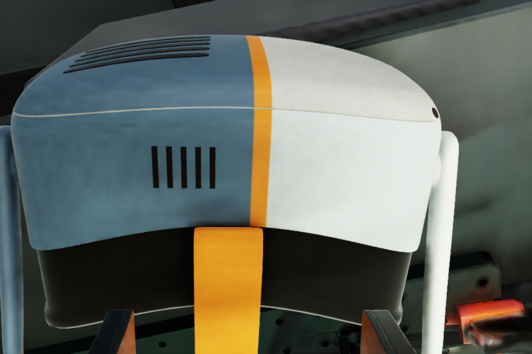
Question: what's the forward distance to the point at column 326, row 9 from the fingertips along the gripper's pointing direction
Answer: 19.4 centimetres in the pointing direction.

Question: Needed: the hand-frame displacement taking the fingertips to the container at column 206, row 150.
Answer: 1.4 centimetres left, 4.7 centimetres up and 3.8 centimetres forward from the fingertips.

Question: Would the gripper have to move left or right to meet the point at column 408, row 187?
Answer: That's right.

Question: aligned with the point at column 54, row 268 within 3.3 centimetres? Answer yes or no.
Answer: no

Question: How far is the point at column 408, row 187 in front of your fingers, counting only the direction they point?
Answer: 5.2 centimetres from the fingertips.

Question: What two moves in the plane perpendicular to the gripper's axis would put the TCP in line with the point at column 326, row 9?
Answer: Move the gripper 5.3 centimetres right and 10.7 centimetres up.

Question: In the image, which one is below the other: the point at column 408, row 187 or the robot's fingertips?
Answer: The robot's fingertips appear below the point at column 408, row 187 in the image.

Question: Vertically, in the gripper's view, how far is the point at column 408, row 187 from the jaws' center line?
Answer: Around 3.0 centimetres up, I think.

